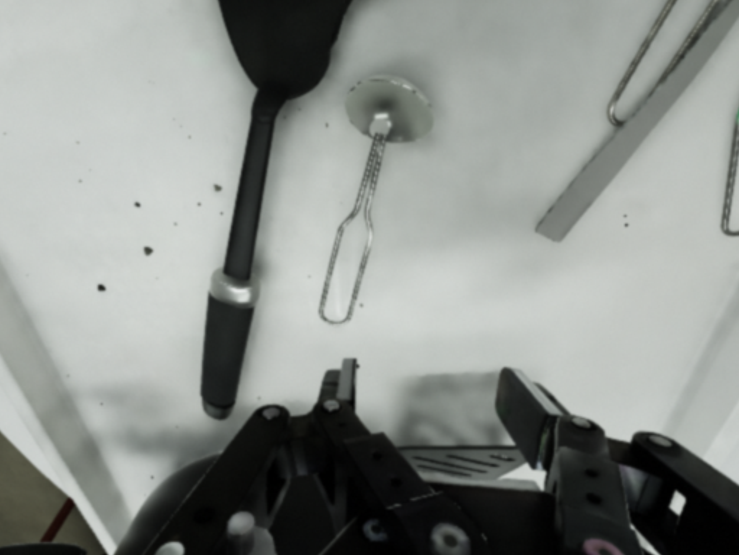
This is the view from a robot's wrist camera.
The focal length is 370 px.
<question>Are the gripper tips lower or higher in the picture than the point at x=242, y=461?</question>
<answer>higher</answer>
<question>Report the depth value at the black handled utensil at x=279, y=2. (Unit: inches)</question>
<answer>5.8 inches</answer>
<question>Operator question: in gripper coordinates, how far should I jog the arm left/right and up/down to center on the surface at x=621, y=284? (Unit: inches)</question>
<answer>right by 4.3 inches, then up by 1.3 inches</answer>
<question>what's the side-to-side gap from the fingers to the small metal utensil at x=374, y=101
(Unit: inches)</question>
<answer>left by 1.0 inches</answer>
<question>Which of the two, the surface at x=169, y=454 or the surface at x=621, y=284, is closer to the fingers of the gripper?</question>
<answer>the surface at x=621, y=284</answer>
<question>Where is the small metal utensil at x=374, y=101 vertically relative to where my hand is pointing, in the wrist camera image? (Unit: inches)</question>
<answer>up by 4.6 inches</answer>
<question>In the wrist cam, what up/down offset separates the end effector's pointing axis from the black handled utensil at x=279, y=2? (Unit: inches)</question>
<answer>up by 6.0 inches</answer>
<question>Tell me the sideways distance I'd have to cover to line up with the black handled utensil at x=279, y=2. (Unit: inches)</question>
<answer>left by 2.5 inches</answer>
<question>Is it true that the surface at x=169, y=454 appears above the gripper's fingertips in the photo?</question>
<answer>no</answer>
